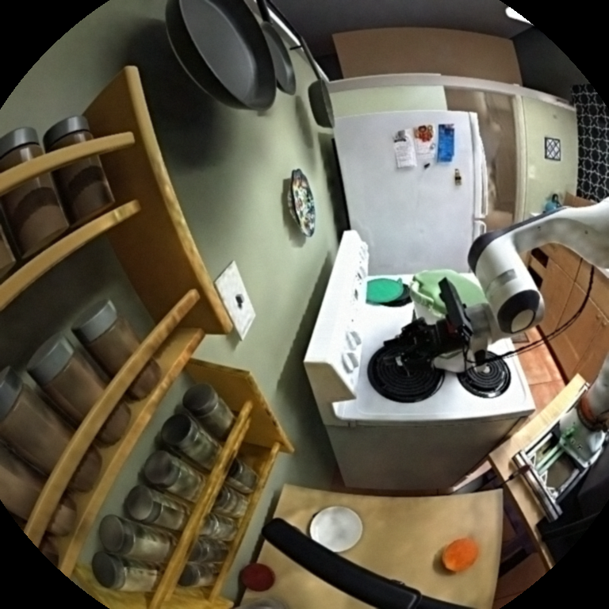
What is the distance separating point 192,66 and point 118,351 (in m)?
0.301

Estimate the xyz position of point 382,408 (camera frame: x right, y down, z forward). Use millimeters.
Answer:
(214, 285, 619)

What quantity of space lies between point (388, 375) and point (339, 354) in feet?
0.827

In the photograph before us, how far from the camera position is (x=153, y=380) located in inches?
6.59

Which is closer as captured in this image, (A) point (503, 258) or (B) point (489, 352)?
(A) point (503, 258)

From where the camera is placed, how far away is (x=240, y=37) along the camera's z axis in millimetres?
256

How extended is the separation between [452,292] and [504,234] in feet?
0.503

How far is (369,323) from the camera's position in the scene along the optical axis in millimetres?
914

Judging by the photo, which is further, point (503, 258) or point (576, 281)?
point (576, 281)

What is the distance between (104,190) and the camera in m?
0.126

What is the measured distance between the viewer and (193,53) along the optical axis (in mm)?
148

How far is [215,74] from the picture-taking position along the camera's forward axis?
0.179 meters

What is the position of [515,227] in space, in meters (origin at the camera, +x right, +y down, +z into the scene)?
(0.383, -0.140, 0.322)

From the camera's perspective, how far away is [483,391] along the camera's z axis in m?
0.566

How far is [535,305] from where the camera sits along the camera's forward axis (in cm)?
27.2

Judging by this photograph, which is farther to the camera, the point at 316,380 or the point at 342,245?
the point at 342,245

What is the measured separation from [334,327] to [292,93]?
1.994 ft
